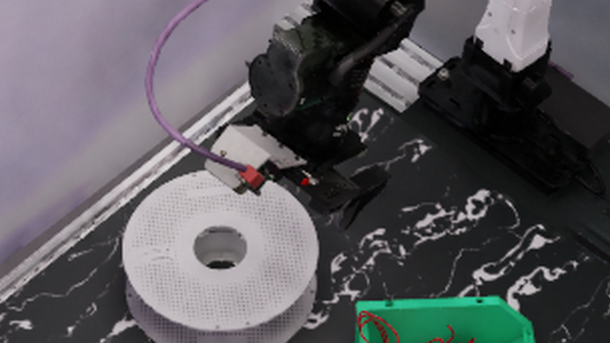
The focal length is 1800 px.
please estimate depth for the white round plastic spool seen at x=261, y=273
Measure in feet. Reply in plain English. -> In this image, the depth of the white round plastic spool seen at x=261, y=273 is roughly 6.0 ft.
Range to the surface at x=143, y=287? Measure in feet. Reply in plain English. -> By my estimate, the surface at x=143, y=287 is 5.9 ft from the camera.
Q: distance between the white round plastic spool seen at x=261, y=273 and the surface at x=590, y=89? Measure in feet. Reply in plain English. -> Straight-line distance, the white round plastic spool seen at x=261, y=273 to the surface at x=590, y=89: 1.6 ft.
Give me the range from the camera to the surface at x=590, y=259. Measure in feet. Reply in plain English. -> Along the camera's viewing axis, the surface at x=590, y=259 is 6.3 ft out.
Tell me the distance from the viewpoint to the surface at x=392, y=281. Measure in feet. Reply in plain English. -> The z-distance from the camera to the surface at x=392, y=281 is 6.2 ft.
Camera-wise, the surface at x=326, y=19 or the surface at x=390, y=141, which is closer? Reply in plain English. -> Of the surface at x=326, y=19 and the surface at x=390, y=141, the lower depth value goes to the surface at x=326, y=19.
